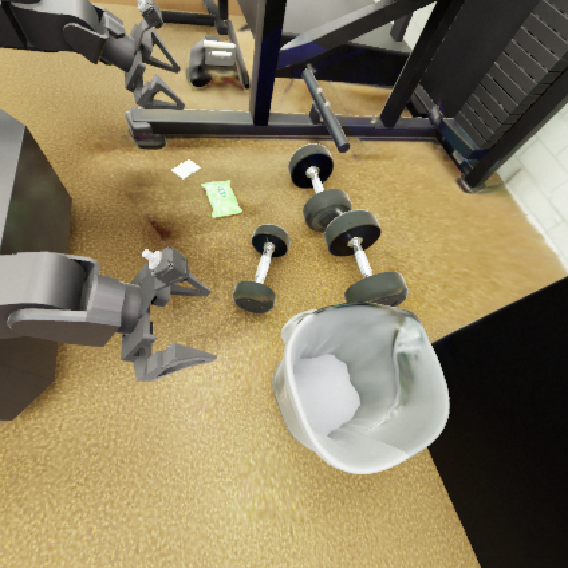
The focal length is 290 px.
[request] The small black dumbbell at (263, 235) and the black exercise machine at (205, 50): how much farther off is the second one? A rough figure will do. Spell it out.
[reply] Forty-three centimetres.
[request] Now determine: the spot at (113, 465) or the large black dumbbell at (351, 239), which is farther from the camera?
[reply] The large black dumbbell at (351, 239).
[request] Which of these two is further from the camera: the spot at (142, 452), the green wet wipe packet at (224, 206)?
[reply] The green wet wipe packet at (224, 206).
